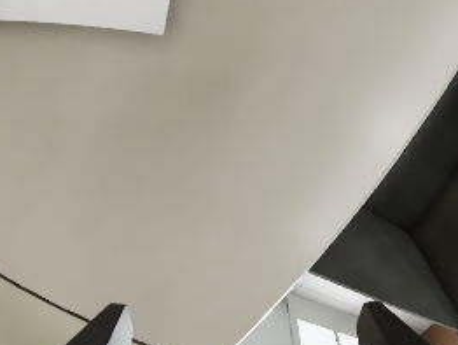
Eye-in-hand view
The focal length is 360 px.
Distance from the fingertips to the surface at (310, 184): 7.5 centimetres.
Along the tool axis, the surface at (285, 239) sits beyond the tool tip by 7.0 centimetres.
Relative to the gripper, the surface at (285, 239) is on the right.
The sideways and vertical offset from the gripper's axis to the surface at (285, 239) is 2.0 centimetres right and 2.4 centimetres down.
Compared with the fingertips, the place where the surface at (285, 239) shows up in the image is higher.
